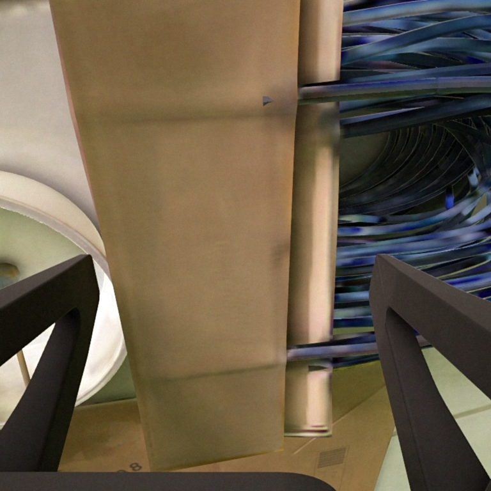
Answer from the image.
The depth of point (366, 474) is 35.3 centimeters.
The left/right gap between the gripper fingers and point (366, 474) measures 9.6 centimeters to the right.
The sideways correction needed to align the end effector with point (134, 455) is 6.5 centimeters to the left.
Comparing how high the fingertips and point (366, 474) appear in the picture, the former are higher.
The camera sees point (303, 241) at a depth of 12.7 centimeters.
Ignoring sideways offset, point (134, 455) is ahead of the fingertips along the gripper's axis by 6.8 centimeters.
